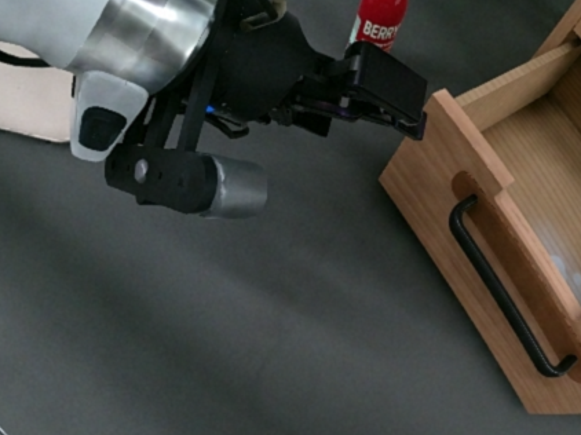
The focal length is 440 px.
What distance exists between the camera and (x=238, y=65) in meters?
0.206

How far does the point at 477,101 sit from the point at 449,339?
0.240m

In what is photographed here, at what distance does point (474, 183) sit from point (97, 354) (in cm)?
37.1

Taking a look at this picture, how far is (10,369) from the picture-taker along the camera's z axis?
36.7cm

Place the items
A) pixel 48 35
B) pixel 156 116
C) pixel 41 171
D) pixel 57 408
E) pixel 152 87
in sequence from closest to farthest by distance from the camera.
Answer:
1. pixel 48 35
2. pixel 152 87
3. pixel 156 116
4. pixel 57 408
5. pixel 41 171

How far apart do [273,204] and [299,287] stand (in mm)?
91

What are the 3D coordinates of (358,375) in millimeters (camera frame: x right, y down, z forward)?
(66, 153, 407)

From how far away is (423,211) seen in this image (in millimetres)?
416

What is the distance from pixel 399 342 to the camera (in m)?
0.423

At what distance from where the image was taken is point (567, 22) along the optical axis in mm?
390

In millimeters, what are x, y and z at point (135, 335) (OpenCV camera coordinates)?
(-148, 114, 398)

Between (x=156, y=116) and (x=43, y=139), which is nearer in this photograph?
(x=156, y=116)

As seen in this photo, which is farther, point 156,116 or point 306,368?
point 306,368

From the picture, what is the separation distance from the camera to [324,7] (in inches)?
22.95

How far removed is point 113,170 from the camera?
0.805 ft

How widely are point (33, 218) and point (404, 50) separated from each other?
0.515m

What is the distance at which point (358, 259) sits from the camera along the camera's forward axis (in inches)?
17.73
